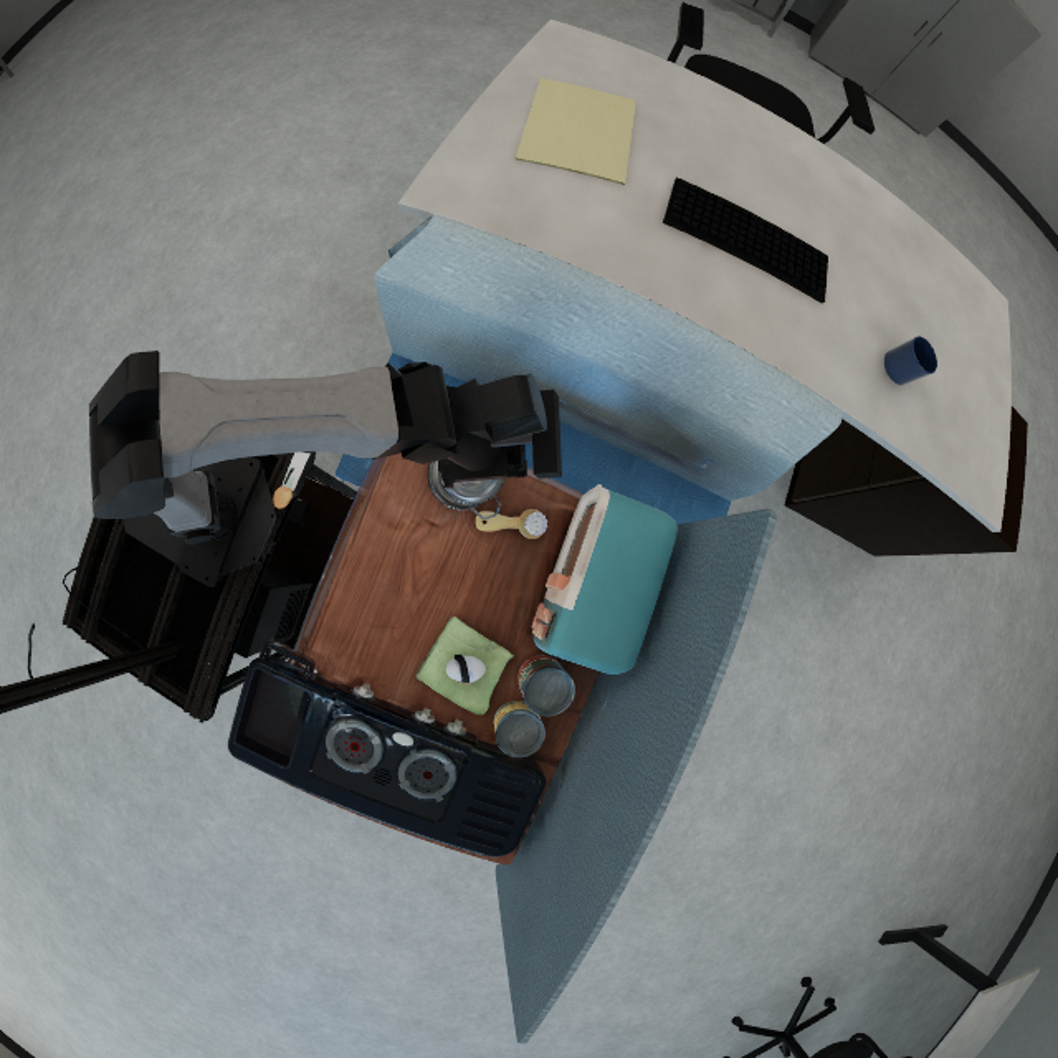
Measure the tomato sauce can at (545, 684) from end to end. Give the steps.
Actual span ~ 6.7 cm
Endpoints: (526, 704), (562, 668)
Span in the image = sqrt((562 - 526)**2 + (704 - 668)**2) = 51 px
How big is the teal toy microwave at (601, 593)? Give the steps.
Actual span ~ 20.6 cm
Endpoints: (577, 662), (634, 499)
Span in the image = sqrt((634 - 577)**2 + (662 - 499)**2) = 173 px
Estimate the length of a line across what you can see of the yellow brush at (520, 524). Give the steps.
Actual span ~ 10.0 cm
Endpoints: (476, 524), (547, 524)
Span in the image = 547 - 476 = 71 px
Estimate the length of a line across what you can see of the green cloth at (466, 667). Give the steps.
Actual span ~ 10.5 cm
Endpoints: (433, 646), (495, 685)
Span in the image = sqrt((495 - 433)**2 + (685 - 646)**2) = 73 px
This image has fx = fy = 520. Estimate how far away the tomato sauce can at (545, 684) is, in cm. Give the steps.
Depth = focal length * actual span / span in the image = 520 * 6.7 / 51 = 68.3 cm
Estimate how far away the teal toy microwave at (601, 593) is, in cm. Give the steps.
Depth = focal length * actual span / span in the image = 520 * 20.6 / 173 = 61.9 cm
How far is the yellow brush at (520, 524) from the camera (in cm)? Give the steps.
Depth = focal length * actual span / span in the image = 520 * 10.0 / 71 = 73.2 cm
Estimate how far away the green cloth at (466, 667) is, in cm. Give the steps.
Depth = focal length * actual span / span in the image = 520 * 10.5 / 73 = 74.8 cm
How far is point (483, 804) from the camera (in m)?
0.668
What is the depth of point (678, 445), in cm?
85.6
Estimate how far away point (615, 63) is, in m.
0.846
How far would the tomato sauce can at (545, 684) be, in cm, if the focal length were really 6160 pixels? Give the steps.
Depth = focal length * actual span / span in the image = 6160 * 6.7 / 51 = 809.3 cm
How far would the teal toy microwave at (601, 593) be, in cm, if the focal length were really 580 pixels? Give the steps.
Depth = focal length * actual span / span in the image = 580 * 20.6 / 173 = 69.1 cm
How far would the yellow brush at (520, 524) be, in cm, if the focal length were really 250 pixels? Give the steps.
Depth = focal length * actual span / span in the image = 250 * 10.0 / 71 = 35.2 cm
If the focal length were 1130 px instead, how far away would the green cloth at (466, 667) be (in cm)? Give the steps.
Depth = focal length * actual span / span in the image = 1130 * 10.5 / 73 = 162.5 cm
